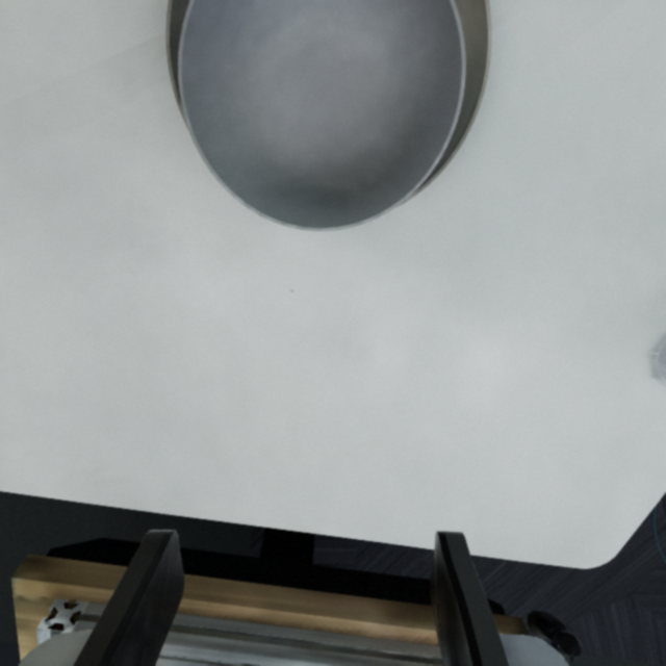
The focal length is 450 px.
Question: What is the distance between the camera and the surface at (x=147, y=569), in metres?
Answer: 0.101

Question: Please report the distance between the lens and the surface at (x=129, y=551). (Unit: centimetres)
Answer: 57.5

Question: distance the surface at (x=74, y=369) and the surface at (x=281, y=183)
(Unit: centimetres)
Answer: 28.7

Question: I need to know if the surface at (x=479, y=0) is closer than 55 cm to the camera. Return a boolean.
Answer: True

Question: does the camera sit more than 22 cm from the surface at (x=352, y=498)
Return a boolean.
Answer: True

